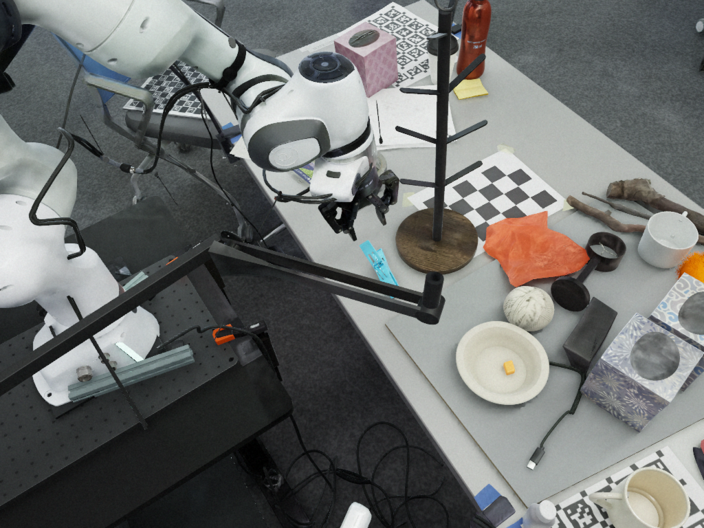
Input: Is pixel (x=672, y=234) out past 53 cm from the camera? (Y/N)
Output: Y
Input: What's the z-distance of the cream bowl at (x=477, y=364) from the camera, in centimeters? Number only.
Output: 104
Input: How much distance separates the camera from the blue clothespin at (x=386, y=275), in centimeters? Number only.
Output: 114
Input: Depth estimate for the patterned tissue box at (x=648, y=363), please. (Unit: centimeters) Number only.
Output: 88
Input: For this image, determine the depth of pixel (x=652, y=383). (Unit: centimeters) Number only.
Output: 86
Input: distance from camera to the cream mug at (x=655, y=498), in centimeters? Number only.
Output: 89
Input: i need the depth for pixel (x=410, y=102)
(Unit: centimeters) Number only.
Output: 149
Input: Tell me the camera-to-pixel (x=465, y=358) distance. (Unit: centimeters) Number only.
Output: 102
